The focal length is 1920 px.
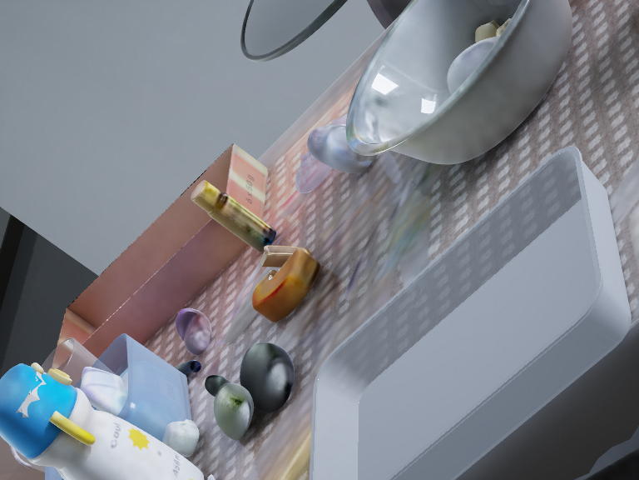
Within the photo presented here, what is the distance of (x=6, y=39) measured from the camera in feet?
11.655

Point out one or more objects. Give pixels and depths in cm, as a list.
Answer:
- plastic tray (527, 258): 147.7 cm

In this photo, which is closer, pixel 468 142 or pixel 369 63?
pixel 468 142

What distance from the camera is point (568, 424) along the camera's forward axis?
1337 millimetres

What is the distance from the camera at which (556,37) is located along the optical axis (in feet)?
5.302

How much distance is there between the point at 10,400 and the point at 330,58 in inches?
78.50

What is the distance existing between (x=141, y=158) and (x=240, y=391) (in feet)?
6.607

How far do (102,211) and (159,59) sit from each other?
358 millimetres

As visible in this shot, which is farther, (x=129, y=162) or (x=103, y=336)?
(x=129, y=162)

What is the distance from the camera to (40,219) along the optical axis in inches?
148.37

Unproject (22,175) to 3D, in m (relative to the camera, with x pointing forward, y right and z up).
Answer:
(3.714, -0.574, 0.125)

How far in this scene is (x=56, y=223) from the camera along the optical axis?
3773 mm

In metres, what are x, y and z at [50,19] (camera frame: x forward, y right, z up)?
(3.527, -0.495, 0.404)

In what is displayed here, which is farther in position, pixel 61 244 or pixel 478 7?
pixel 61 244

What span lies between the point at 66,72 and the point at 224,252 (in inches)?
65.18

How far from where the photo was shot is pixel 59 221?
3770 mm

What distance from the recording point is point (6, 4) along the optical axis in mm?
3513

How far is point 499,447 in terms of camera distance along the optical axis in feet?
4.450
